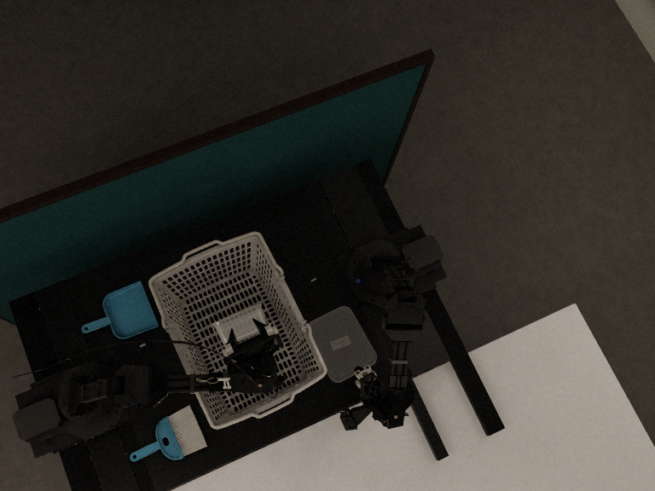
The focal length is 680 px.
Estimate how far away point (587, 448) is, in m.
2.017
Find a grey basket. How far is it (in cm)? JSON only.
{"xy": [306, 330], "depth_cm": 179.5}
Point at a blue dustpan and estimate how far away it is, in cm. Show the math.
Location: (131, 305)
Opposite edges: (82, 330), (149, 303)
Size in the image = √((149 - 82)² + (330 - 303)²) = 72 px
Real size ≈ 20.1 cm
Depth = focal length · real size / size in the image = 680 · 20.1 / 72 = 189.8 cm
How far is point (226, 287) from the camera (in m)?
2.054
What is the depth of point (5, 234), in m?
1.879
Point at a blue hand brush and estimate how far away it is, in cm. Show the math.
Location: (191, 431)
Opposite edges: (130, 459), (198, 425)
Size in the image = √((198 - 130)² + (459 - 425)²) = 76 px
Real size ≈ 20.4 cm
Depth = focal length · real size / size in the image = 680 · 20.4 / 76 = 182.5 cm
